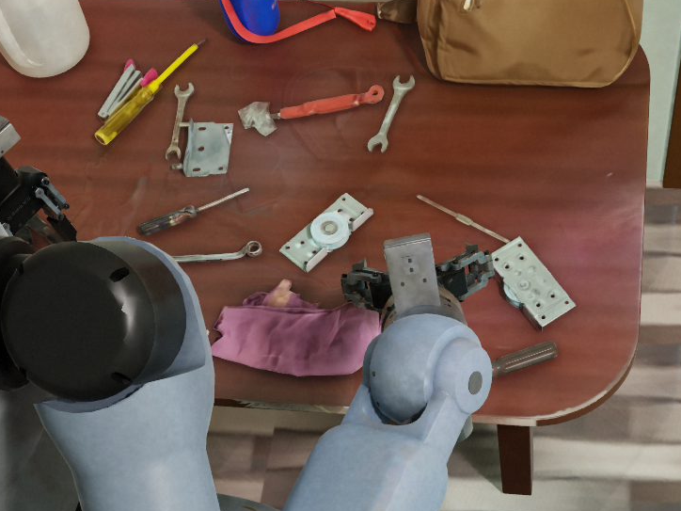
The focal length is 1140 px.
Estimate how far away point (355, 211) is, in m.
1.393
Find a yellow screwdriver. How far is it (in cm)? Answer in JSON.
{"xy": [134, 111], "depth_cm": 147.2}
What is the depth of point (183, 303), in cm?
76.4
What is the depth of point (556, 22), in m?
1.388
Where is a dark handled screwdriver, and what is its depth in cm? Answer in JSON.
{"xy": [151, 226], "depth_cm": 138.9}
